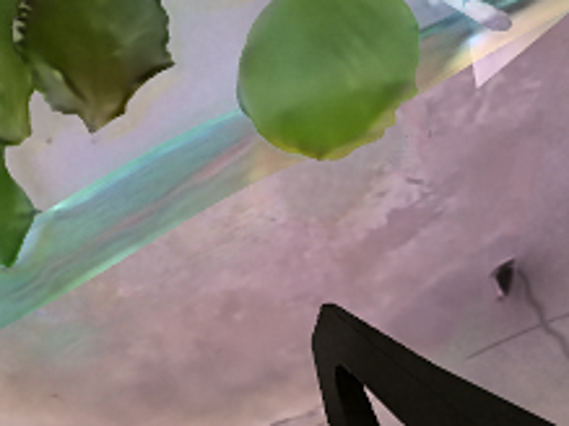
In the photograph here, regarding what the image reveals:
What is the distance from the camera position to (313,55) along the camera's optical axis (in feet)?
0.617

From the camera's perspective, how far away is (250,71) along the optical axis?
0.184 meters

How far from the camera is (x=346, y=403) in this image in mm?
109

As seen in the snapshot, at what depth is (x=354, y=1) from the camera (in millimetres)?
178

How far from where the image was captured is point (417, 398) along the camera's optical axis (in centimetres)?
8.6

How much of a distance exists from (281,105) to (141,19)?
0.219 ft

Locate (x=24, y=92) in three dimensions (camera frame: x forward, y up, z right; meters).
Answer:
(0.171, 0.049, -0.104)

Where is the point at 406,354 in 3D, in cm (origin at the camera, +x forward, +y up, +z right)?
(9.5, -2.6, 2.0)

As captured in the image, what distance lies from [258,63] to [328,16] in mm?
28

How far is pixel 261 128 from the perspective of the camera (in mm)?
192

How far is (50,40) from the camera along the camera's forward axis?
0.170m

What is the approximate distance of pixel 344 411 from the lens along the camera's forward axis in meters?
0.108

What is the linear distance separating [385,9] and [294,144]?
5.5cm
